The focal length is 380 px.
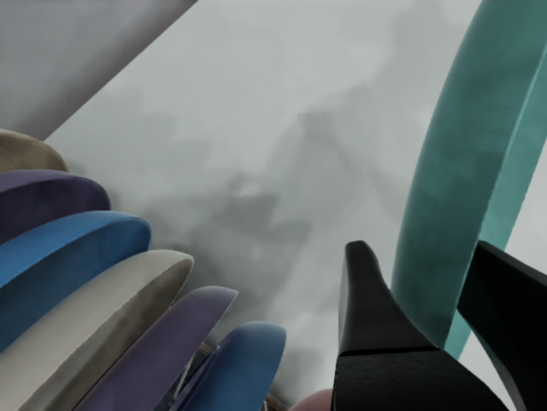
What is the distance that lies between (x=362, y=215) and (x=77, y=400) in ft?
0.90

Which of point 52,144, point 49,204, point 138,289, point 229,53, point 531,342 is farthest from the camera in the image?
point 229,53

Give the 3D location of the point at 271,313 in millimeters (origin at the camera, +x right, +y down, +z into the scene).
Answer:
(-2, 93, 330)

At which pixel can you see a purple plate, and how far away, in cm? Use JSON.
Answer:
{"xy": [129, 378], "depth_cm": 14.7}

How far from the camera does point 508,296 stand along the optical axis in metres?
0.09

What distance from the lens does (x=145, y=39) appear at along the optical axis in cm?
39.3

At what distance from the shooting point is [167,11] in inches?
15.26

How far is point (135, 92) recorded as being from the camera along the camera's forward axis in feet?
1.11

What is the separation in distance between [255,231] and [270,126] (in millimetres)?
97

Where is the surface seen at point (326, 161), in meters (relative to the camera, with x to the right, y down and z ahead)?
(0.049, -0.040, 0.352)

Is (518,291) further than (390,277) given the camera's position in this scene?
No

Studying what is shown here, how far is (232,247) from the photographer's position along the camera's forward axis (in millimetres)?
333

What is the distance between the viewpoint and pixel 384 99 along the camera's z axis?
1.201ft

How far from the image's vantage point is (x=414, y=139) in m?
0.36

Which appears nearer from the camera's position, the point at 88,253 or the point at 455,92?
the point at 455,92

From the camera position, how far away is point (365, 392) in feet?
0.15

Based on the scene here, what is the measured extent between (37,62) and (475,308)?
13.26 inches

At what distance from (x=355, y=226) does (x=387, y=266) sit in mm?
46
